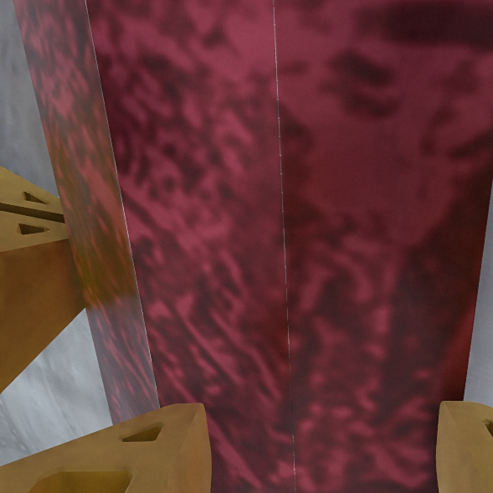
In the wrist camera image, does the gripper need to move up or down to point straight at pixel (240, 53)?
up
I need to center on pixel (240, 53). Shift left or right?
left
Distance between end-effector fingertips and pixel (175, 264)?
33 mm
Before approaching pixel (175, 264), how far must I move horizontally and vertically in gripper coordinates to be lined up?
left by 23 mm / up by 18 mm
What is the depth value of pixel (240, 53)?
76 mm
